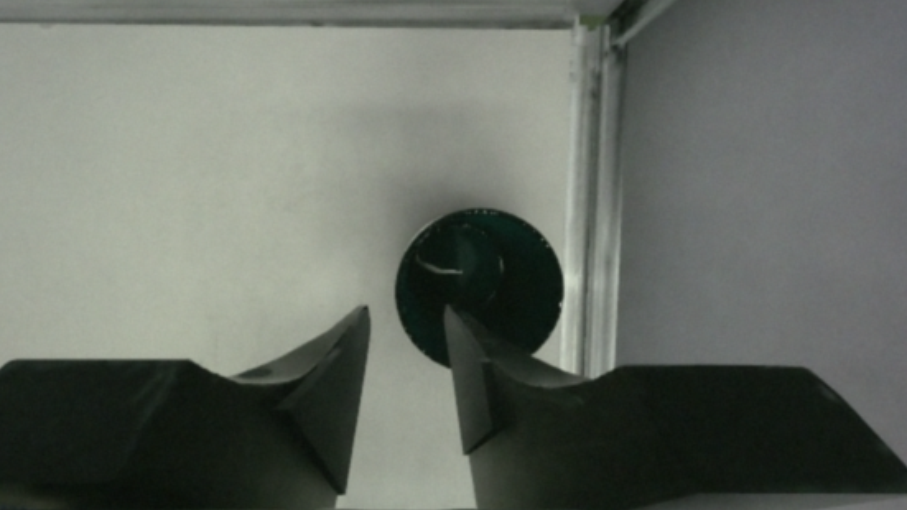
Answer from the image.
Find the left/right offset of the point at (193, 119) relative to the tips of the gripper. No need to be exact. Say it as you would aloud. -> Left seven inches
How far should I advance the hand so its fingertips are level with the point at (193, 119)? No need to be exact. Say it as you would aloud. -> Six inches
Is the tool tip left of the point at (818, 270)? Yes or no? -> Yes
